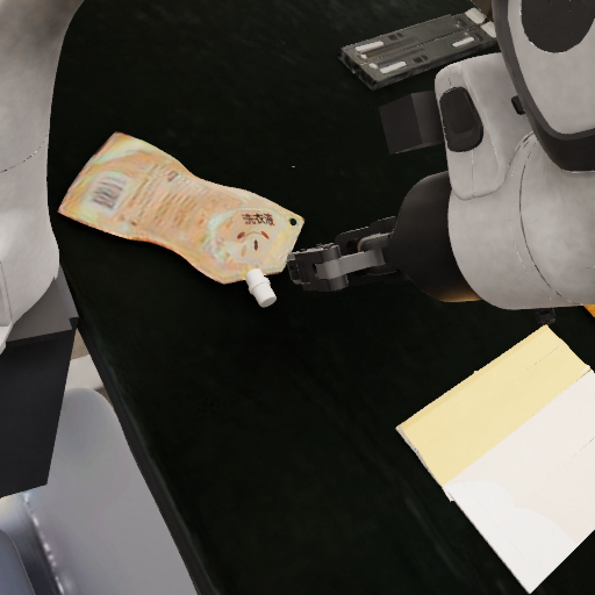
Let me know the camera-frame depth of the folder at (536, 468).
0.605m

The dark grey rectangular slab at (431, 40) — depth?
0.932m

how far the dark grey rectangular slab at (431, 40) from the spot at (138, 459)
0.659m

